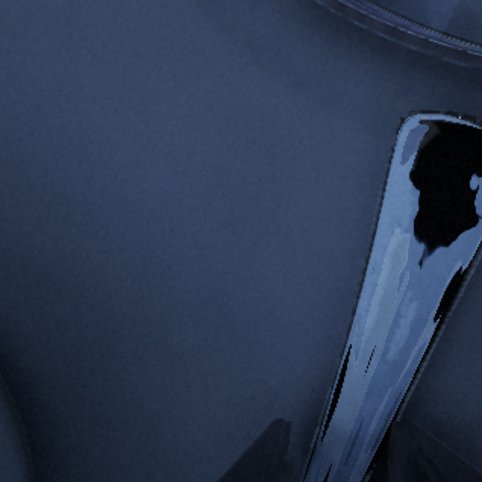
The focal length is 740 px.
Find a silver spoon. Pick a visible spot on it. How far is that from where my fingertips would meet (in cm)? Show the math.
Where the fingertips would meet: pixel (342, 439), depth ~ 11.3 cm
Silver spoon: pixel (416, 275), depth ~ 10.7 cm
Ahead = object depth - fingertip depth = 10.7 - 11.3 = -0.6 cm
Right of the fingertips ~ 1.0 cm
Down from the fingertips ~ -2.5 cm
Total distance = sqrt(ahead**2 + right**2 + down**2) = sqrt((-0.6)**2 + 1.0**2 + (-2.5)**2) = 2.8 cm
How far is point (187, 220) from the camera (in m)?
0.12
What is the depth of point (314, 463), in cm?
11.6
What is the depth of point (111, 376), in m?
0.13
